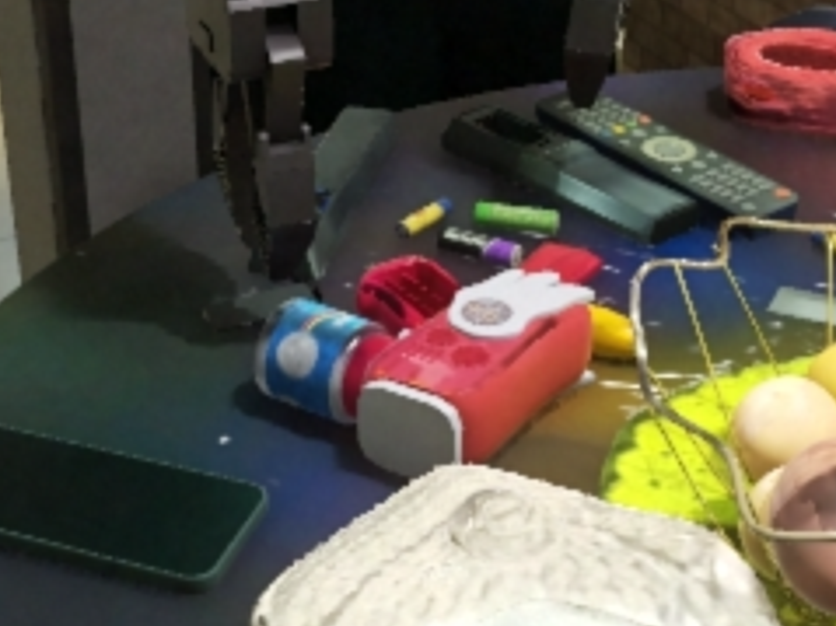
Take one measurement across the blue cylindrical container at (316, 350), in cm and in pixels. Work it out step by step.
Actual size ≈ 5.2 cm
Edges: (297, 405), (332, 308)
Size in the image = √((332 - 297)² + (405 - 308)²) = 103 px
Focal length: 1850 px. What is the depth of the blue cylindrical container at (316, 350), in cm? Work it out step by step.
Distance from the camera = focal length · actual size / size in the image = 1850 · 5.2 / 103 = 93.4 cm
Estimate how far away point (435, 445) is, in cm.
87.4
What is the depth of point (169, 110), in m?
1.46
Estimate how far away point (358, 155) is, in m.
1.16
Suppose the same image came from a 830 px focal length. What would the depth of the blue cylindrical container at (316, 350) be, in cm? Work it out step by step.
Distance from the camera = focal length · actual size / size in the image = 830 · 5.2 / 103 = 41.9 cm
